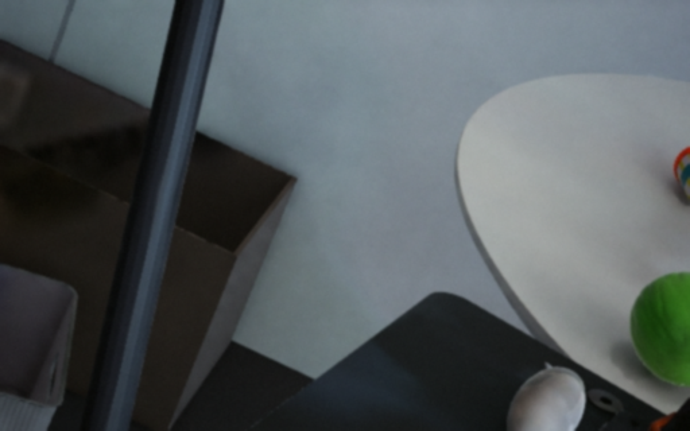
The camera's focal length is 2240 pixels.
For this photo, is the washer located at column 617, row 404 or point column 310, row 177 closer to the camera? -> That's the washer located at column 617, row 404.
I want to know how far point column 115, row 142 is from the camera. Report lengths in m. -> The camera is 3.01 meters from point column 115, row 142.
Which is nearest the camera out of point column 613, row 208 and point column 15, row 0? -> Point column 613, row 208 is closer.
farther from camera: point column 216, row 208 than point column 578, row 151? Write 1 for yes and 0 for no. -> 1
Tell me the distance between the camera and point column 625, row 34. Report lengths in m. -> 2.82 meters or so.
Judging from the image, how far is point column 625, row 34 from the washer located at column 617, row 404? Report lengths in m. -> About 1.43 meters.
Please give distance of point column 15, row 0 from point column 216, row 208. Report lengths in m. -> Somewhere around 0.39 meters.
Find the distance between point column 613, row 208 and point column 115, row 142. Report lengths in m. -> Straight line: 1.25 meters.
